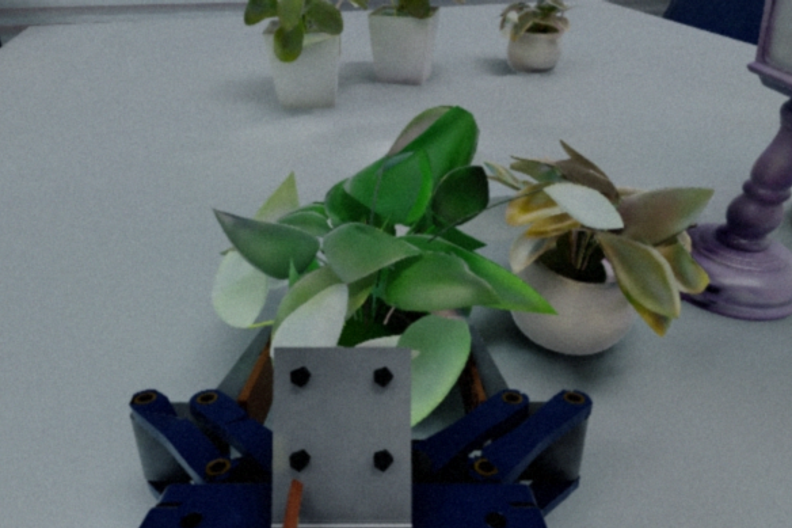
Compared with the fingertips, the spot at pixel (56, 244) sits off to the side by 20 centimeters to the left.
Compared with the fingertips, the spot at pixel (170, 202) sits off to the side by 14 centimeters to the left.
Compared with the fingertips, the spot at pixel (643, 158) sits off to the side by 21 centimeters to the right.
Depth-wise, along the approach, the spot at pixel (643, 158) lies in front of the fingers by 22 centimeters.
The gripper, to aim squarely at the spot at pixel (56, 244), must move in the image up.
Moving straight along its axis, the tool tip reaches the level of the spot at pixel (56, 244) after 10 centimeters.
To be aimed dead at the spot at pixel (170, 202), I should move in my camera view up.
